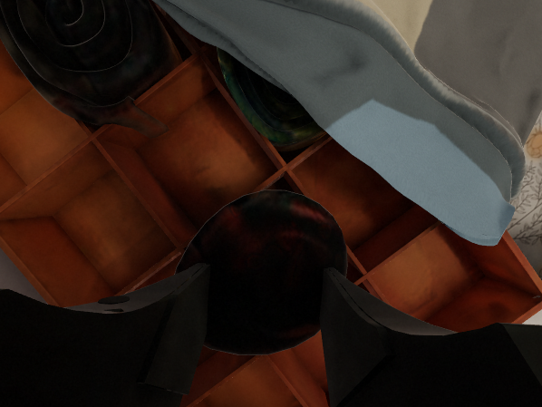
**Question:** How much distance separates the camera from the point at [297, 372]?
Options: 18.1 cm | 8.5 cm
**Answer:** 18.1 cm

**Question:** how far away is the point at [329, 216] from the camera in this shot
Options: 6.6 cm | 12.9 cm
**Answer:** 12.9 cm

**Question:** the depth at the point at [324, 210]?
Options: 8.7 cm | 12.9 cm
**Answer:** 12.9 cm

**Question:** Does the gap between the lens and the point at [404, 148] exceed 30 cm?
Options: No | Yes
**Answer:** No

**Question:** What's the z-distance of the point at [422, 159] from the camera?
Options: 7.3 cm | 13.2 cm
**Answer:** 13.2 cm

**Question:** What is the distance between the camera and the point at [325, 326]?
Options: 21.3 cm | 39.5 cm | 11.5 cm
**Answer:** 11.5 cm

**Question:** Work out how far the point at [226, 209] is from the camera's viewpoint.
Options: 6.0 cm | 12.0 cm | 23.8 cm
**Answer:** 12.0 cm

